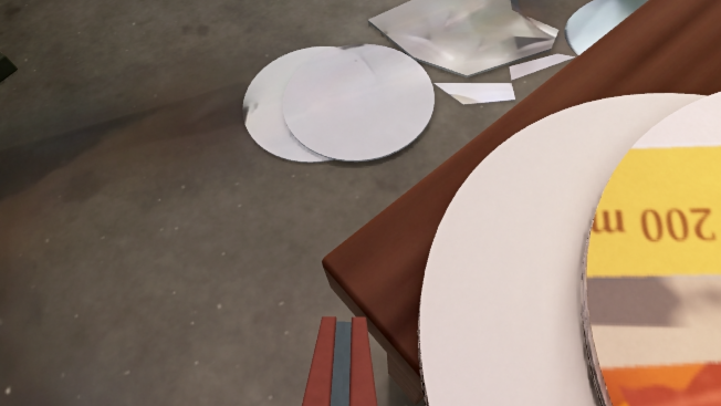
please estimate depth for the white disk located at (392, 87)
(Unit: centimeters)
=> 61.6cm
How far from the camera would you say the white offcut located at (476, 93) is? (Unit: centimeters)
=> 60.8cm
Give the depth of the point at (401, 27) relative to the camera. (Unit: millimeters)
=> 675mm
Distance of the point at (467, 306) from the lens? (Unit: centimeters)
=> 15.1cm
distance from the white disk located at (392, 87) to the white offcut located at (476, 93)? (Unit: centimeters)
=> 11.3cm
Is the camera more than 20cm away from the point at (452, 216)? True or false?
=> false
